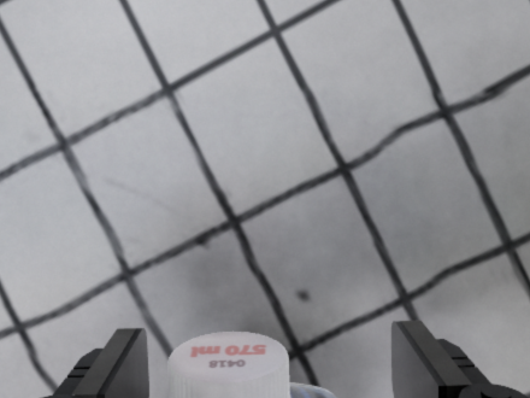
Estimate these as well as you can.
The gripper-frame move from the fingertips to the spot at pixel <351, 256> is 1.1 inches right, 0.7 inches up and 1.4 inches forward.
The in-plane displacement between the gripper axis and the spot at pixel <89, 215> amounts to 2.2 inches left and 1.3 inches up.
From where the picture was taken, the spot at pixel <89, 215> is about 6.9 inches away.
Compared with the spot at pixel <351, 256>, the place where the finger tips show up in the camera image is lower.
